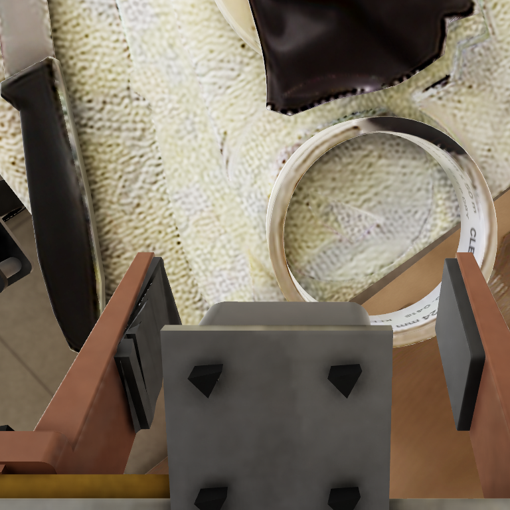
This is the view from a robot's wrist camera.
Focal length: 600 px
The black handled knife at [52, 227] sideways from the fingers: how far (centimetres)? Left: 10.1cm.
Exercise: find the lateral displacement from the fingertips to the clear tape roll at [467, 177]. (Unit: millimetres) Right: 61mm.
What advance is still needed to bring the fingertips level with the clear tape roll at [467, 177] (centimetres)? Roughly 8.5cm.
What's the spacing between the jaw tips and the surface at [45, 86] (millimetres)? Roughly 137mm.
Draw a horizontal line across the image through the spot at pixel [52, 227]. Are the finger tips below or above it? Below.
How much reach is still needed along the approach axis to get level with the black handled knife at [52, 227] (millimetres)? Roughly 70mm.
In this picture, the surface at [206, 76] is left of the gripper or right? Left.
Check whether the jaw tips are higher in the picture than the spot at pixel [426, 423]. Yes.
